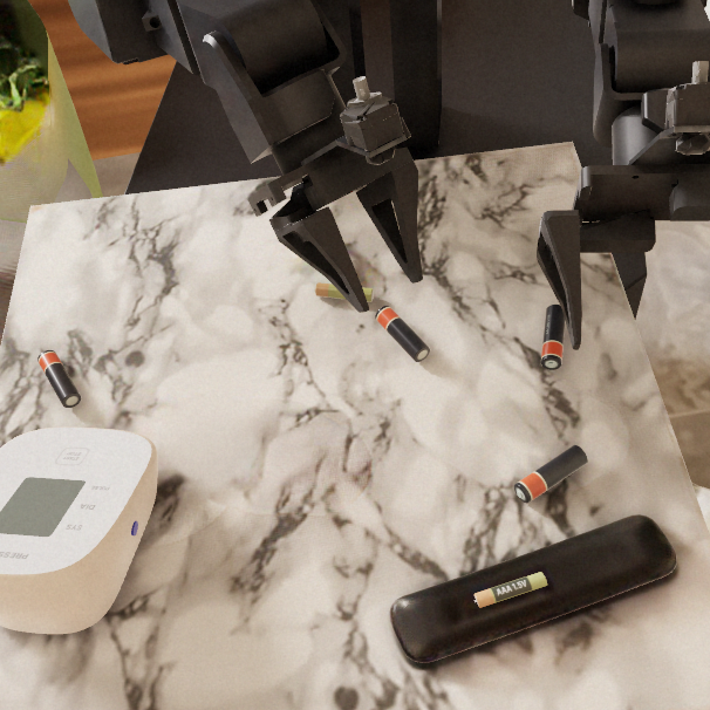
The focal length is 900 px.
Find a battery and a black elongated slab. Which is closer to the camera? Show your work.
Battery: at (391, 319), depth ~ 63.7 cm
Black elongated slab: at (509, 600), depth ~ 50.7 cm
Depths: 50.7 < 63.7
Answer: black elongated slab
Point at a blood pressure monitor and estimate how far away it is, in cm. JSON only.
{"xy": [31, 546], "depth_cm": 49.2}
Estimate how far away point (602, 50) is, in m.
0.558
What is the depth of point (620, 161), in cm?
54.5
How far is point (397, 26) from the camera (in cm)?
96.5
